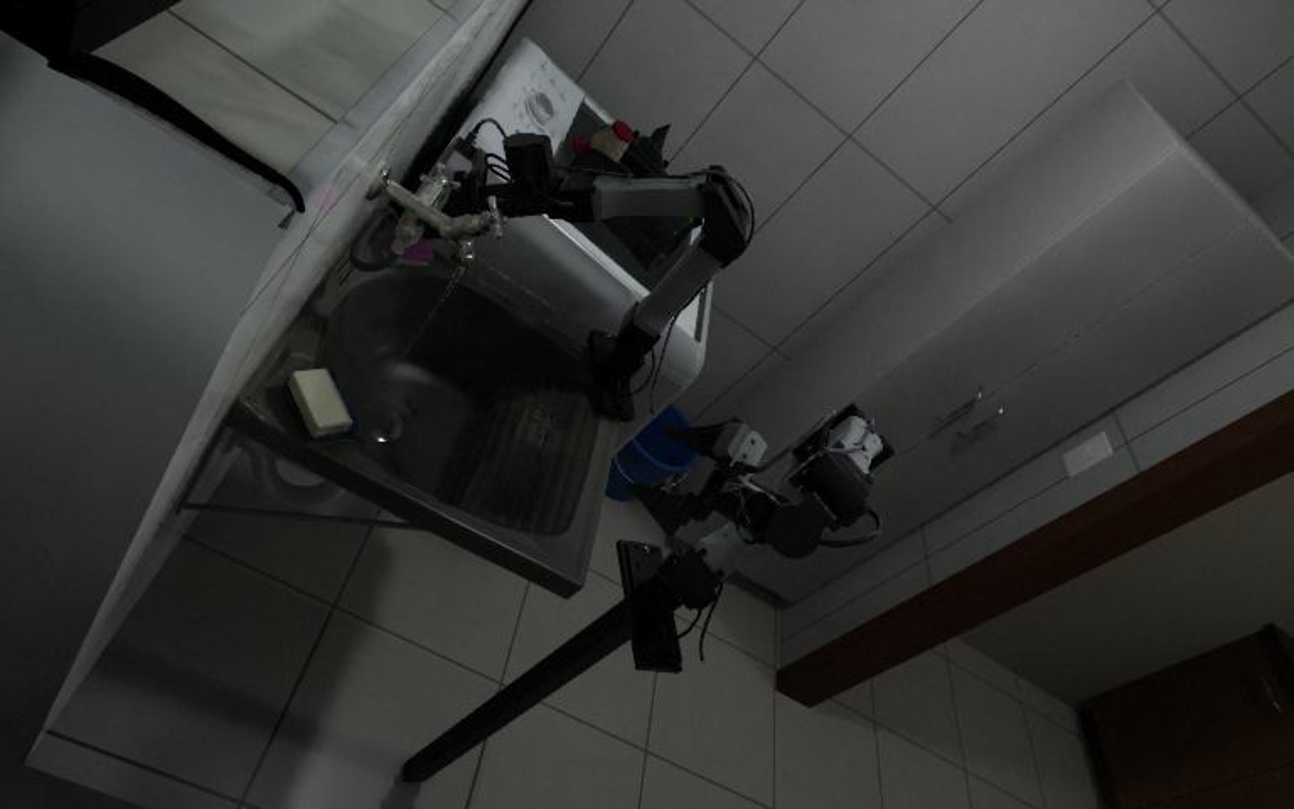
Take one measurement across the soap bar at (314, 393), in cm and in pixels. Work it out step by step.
Real size ≈ 9.6 cm
Endpoints: (303, 370), (335, 434)
Size in the image = √((335 − 303)² + (434 − 370)²) = 72 px
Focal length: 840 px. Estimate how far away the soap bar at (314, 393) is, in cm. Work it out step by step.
Distance from the camera = focal length × real size / size in the image = 840 × 9.6 / 72 = 112.0 cm
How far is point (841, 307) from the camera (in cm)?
246.3
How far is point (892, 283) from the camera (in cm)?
233.5
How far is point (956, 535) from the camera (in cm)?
237.1
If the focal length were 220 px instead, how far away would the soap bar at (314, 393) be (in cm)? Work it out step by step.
Distance from the camera = focal length × real size / size in the image = 220 × 9.6 / 72 = 29.3 cm
